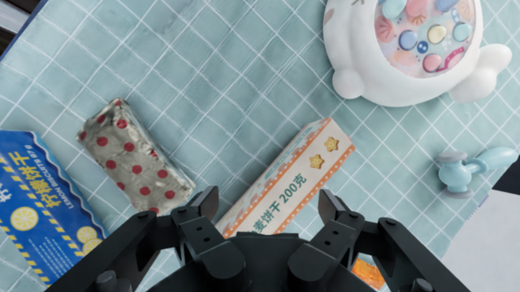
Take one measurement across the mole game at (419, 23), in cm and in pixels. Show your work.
Real span ≈ 20.5 cm
Opposite edges: (323, 28), (482, 21)
Span in pixels = √((482 − 323)² + (28 − 21)²) = 159 px
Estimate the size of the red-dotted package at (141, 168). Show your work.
Real span ≈ 14.8 cm
Opposite edges: (95, 113), (173, 207)
Span in pixels = √((173 − 95)² + (207 − 113)²) = 122 px
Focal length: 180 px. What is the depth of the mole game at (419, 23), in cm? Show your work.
Depth = focal length × real span ÷ span in pixels = 180 × 20.5 ÷ 159 = 23.2 cm
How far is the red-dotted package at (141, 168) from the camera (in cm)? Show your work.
Depth = focal length × real span ÷ span in pixels = 180 × 14.8 ÷ 122 = 21.8 cm
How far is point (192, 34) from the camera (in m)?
0.240
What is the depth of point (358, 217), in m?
0.102
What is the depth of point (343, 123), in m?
0.276
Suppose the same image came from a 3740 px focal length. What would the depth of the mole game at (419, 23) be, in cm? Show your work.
Depth = focal length × real span ÷ span in pixels = 3740 × 20.5 ÷ 159 = 482.2 cm
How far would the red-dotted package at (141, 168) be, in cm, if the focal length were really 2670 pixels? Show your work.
Depth = focal length × real span ÷ span in pixels = 2670 × 14.8 ÷ 122 = 323.9 cm
